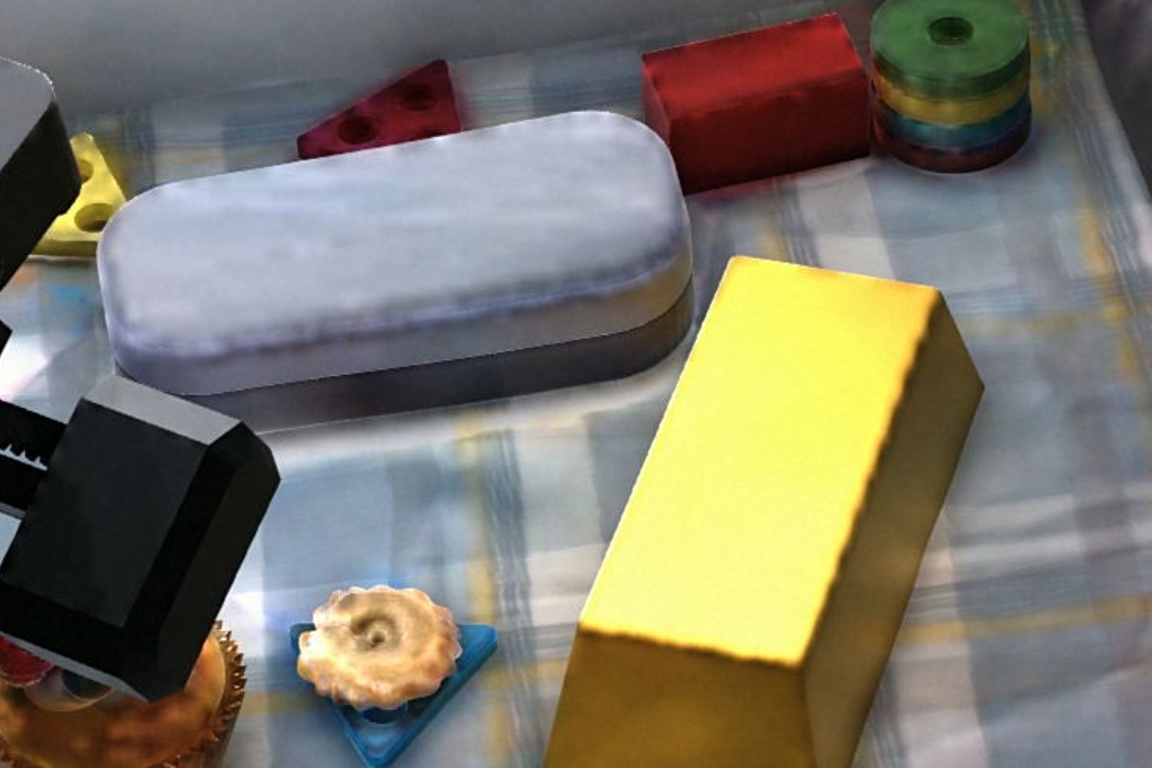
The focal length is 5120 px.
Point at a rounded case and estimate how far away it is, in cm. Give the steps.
Location: (247, 301)
Opposite edges: (107, 329), (690, 229)
Size in the image = √((690 - 107)² + (329 - 229)²) = 592 px
Real size ≈ 15.8 cm
Distance = focal length · real size / size in the image = 5120 · 15.8 / 592 = 136.6 cm
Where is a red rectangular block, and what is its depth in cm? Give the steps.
Location: (795, 103)
Opposite edges: (742, 33), (773, 177)
Size in the image = √((773 - 742)² + (177 - 33)²) = 147 px
Real size ≈ 4.2 cm
Distance = focal length · real size / size in the image = 5120 · 4.2 / 147 = 146.3 cm
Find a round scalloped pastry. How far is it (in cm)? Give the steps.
Location: (402, 627)
Opposite edges: (300, 651), (459, 643)
Size in the image = √((459 - 300)² + (651 - 643)²) = 159 px
Real size ≈ 4.0 cm
Distance = focal length · real size / size in the image = 5120 · 4.0 / 159 = 128.8 cm
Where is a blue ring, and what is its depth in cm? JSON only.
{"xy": [929, 139], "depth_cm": 143.1}
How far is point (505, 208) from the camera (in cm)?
138.2
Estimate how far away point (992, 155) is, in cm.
143.3
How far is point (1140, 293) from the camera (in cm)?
139.1
